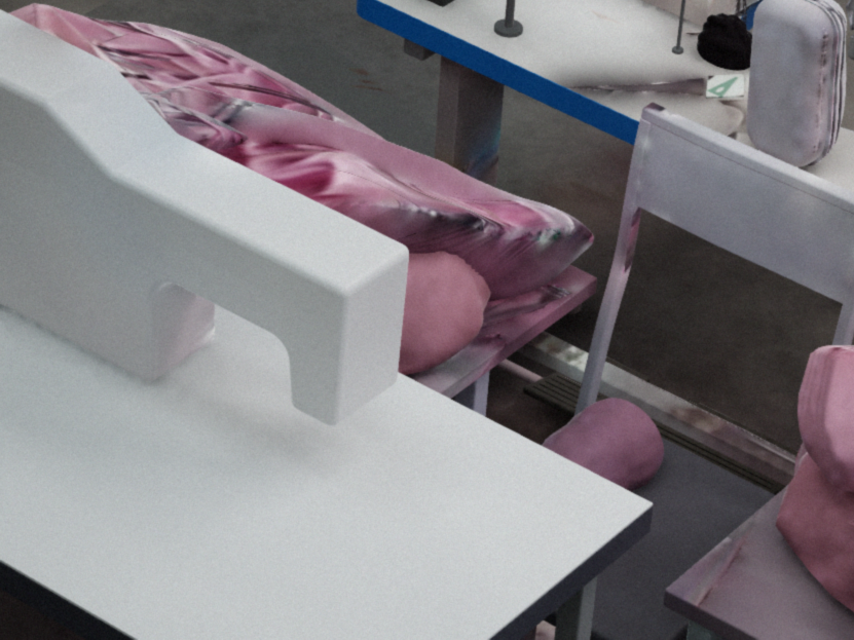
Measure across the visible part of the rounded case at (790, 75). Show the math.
Real span: about 12.4 cm
Opposite edges: (749, 73), (845, 80)
Apparent span = sqrt((845 - 749)^2 + (80 - 73)^2) = 96 px
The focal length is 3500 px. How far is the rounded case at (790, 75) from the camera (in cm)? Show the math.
Depth = focal length * real span / apparent span = 3500 * 12.4 / 96 = 452.1 cm
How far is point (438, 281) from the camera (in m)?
4.313
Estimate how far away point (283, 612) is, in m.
3.753
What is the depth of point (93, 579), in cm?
377.2
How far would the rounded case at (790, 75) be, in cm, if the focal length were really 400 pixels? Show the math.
Depth = focal length * real span / apparent span = 400 * 12.4 / 96 = 51.7 cm
